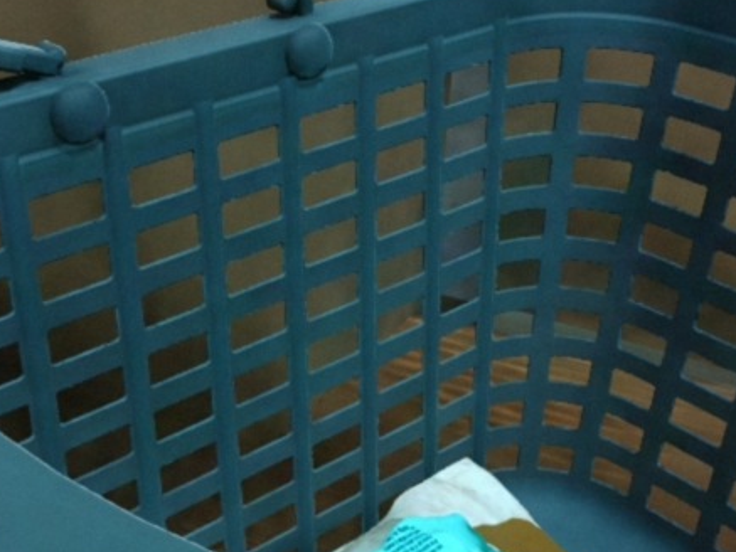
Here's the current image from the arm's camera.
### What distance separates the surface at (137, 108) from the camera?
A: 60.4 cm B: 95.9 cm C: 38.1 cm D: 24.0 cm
C: 38.1 cm

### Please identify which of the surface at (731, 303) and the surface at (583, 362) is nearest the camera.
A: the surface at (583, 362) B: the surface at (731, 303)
B: the surface at (731, 303)

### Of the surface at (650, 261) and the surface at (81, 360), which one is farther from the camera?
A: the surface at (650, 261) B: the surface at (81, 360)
A: the surface at (650, 261)

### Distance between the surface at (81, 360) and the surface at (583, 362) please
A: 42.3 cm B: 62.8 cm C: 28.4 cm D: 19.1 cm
A: 42.3 cm

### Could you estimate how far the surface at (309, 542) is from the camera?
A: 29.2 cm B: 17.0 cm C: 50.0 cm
C: 50.0 cm

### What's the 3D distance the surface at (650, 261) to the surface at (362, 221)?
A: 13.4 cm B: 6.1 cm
A: 13.4 cm

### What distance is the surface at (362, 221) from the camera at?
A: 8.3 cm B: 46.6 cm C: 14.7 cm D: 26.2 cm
B: 46.6 cm

